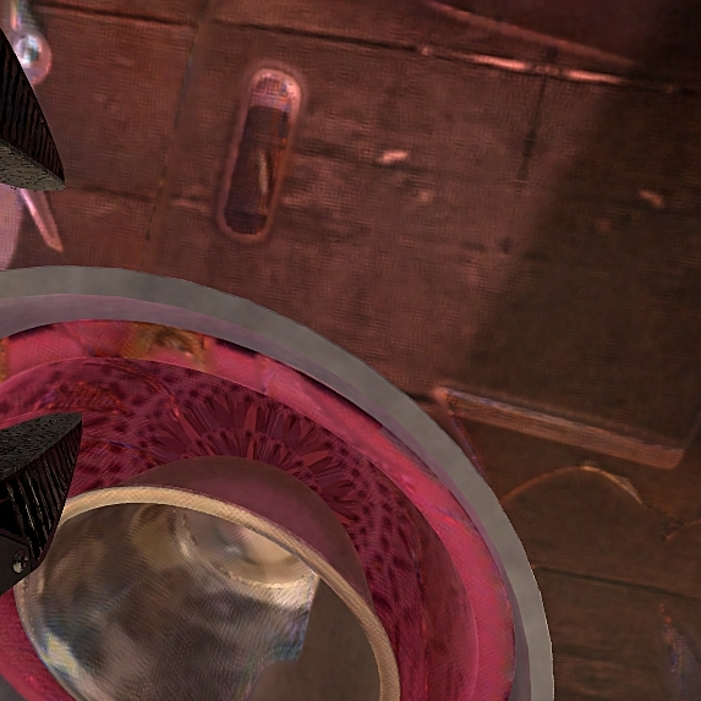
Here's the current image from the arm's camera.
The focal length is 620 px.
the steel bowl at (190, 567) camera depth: 356 mm
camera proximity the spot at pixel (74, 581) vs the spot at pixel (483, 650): The spot at pixel (483, 650)
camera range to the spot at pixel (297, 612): 349 mm
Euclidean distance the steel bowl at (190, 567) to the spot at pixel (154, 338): 203 mm
